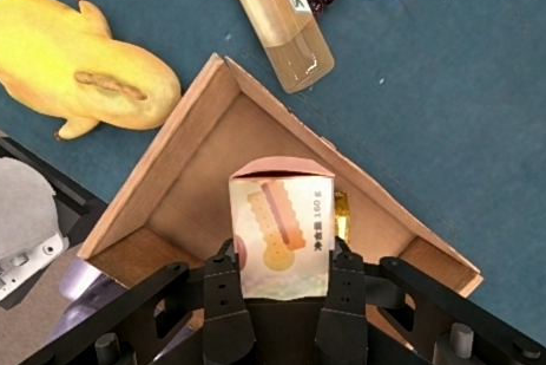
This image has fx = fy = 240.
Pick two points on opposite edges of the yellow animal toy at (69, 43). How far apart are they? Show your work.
Real span ≈ 13.2 cm
Edges: (21, 102), (98, 9)
Span in the image = √((98 − 21)² + (102 − 9)²) = 121 px
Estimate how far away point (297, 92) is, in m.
0.329
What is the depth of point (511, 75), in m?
0.331
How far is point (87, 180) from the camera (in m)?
0.345
